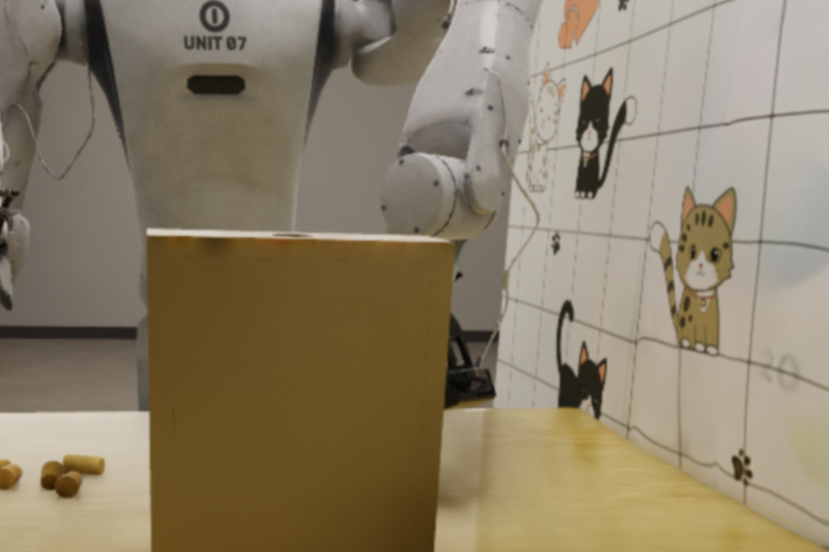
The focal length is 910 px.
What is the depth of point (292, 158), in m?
1.197
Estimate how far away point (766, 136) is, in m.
0.876
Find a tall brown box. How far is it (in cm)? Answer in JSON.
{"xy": [251, 368], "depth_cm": 66.7}
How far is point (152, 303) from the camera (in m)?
0.642
